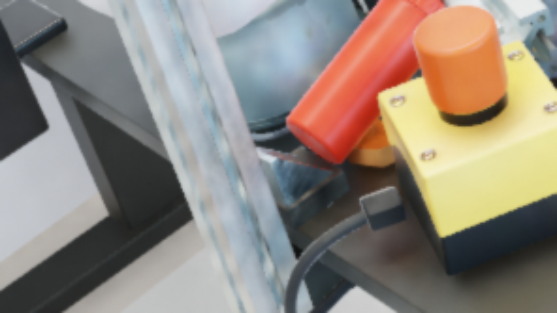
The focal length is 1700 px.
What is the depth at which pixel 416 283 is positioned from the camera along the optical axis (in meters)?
0.76

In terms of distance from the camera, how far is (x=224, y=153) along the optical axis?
0.79m

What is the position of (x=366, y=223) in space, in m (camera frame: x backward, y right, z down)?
(-0.772, 0.040, 0.030)

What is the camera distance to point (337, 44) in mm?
889

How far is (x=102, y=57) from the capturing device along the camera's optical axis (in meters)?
0.98

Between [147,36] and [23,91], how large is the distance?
0.29 metres

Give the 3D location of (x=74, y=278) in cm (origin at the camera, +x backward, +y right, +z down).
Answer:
(-193.2, -22.8, 13.6)

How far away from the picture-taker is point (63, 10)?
1.04m

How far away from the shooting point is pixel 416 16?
0.81 meters

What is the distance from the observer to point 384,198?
0.77 meters

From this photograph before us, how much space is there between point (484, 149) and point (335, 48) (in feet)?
0.59

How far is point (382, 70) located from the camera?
809 mm

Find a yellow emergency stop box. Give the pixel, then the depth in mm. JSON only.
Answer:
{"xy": [477, 180], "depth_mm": 728}
